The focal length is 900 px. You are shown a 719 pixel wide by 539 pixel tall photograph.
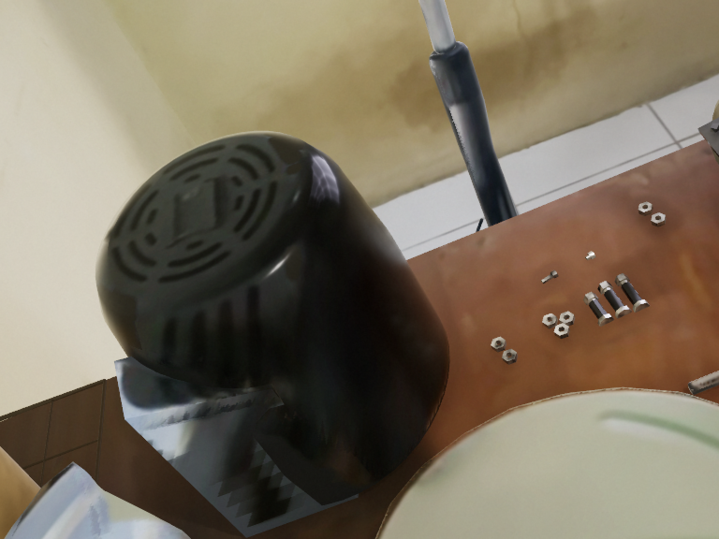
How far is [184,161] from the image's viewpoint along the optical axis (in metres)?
0.428

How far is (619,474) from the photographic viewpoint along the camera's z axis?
0.366 meters

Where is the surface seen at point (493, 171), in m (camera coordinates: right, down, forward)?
(0.146, -0.106, 0.977)

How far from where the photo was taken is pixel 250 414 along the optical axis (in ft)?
1.255

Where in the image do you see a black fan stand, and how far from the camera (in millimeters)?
[460, 82], 887 millimeters

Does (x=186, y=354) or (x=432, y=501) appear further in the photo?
(x=432, y=501)

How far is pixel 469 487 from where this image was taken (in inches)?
15.54

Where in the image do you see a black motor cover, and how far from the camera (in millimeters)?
(279,320), 363 millimeters

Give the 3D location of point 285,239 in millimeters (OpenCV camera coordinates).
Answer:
(-30, -12, 367)

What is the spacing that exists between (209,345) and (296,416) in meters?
0.052

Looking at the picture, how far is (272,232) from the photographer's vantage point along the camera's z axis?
1.217 ft

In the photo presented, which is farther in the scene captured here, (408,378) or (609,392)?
(408,378)

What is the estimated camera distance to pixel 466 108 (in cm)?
90.6

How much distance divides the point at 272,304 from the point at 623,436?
15.7 centimetres

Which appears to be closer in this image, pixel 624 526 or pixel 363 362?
pixel 624 526

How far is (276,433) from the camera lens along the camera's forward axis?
391 mm

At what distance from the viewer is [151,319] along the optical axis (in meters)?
0.369

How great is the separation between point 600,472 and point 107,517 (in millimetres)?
236

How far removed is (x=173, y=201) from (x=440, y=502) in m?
0.180
